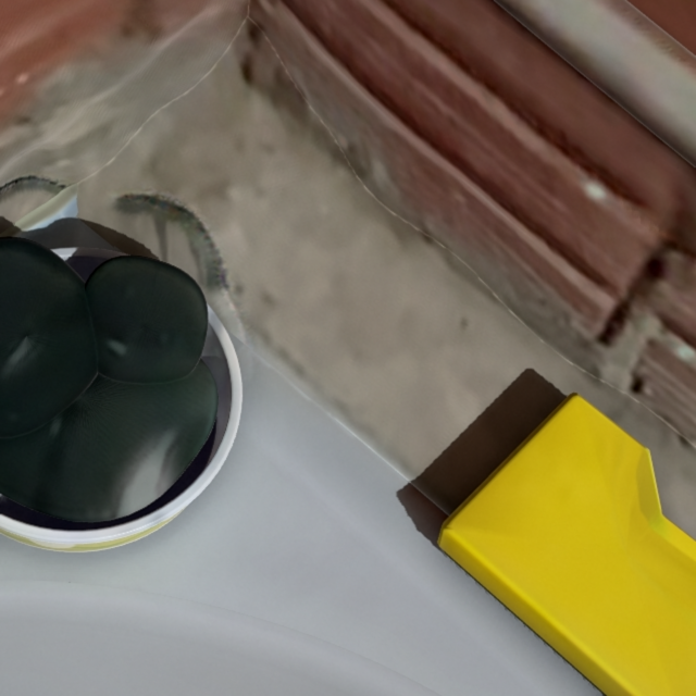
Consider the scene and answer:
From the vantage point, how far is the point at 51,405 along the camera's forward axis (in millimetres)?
578

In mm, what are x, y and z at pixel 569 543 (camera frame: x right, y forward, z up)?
(75, 566, -66)

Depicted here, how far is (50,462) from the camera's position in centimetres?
57.2

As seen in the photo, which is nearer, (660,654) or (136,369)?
(660,654)

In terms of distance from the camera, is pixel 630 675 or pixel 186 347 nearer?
pixel 630 675

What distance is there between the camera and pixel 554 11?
471 mm

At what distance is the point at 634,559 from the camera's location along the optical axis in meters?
0.564

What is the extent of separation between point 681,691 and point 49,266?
258 millimetres

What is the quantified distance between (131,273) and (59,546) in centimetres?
9.9

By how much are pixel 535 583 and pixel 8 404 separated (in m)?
0.189

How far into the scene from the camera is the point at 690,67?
0.460m

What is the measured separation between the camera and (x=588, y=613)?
554 mm

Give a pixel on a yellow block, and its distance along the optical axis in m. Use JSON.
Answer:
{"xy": [618, 591], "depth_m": 0.559}

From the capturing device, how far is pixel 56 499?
565 millimetres

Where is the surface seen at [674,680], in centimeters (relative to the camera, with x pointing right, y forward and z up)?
(10.7, 54.5, -10.9)

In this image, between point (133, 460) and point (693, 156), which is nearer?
point (693, 156)

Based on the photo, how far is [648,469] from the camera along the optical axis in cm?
57.8
